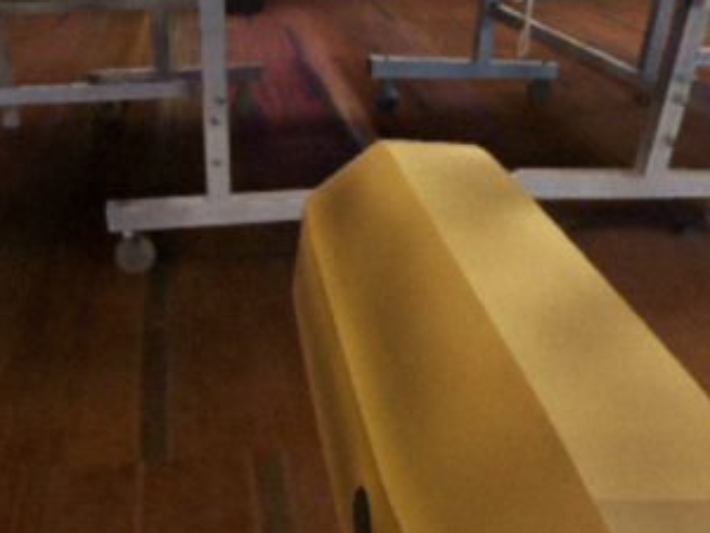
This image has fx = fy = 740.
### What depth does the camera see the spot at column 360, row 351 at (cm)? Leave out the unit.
7.4

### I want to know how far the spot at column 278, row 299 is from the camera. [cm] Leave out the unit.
157.3

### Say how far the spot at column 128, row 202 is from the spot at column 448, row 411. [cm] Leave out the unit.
157.7

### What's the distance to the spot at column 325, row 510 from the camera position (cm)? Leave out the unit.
110.5

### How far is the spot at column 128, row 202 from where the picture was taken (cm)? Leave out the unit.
155.1

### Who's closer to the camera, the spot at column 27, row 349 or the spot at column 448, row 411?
spot at column 448, row 411

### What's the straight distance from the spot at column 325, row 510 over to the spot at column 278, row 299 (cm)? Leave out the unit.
56.3

